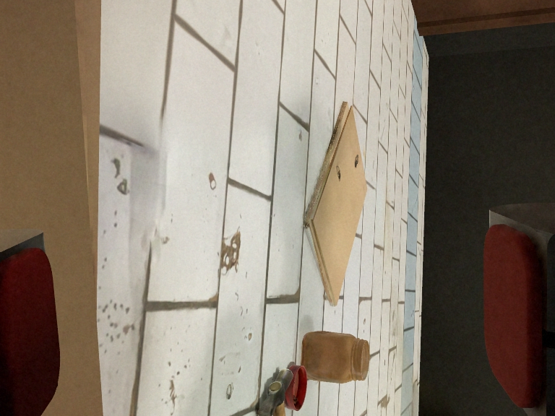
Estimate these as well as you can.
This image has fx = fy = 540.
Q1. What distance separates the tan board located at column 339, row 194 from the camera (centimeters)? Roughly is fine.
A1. 98 centimeters

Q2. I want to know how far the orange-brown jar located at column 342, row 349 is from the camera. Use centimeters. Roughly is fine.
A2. 81 centimeters

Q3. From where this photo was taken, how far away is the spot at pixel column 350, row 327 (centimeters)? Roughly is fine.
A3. 113 centimeters

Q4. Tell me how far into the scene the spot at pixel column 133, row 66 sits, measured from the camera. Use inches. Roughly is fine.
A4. 17 inches

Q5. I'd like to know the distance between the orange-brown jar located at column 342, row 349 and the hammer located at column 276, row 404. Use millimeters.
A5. 156 millimeters

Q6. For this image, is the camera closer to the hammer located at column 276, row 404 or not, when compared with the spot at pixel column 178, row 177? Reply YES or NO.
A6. NO

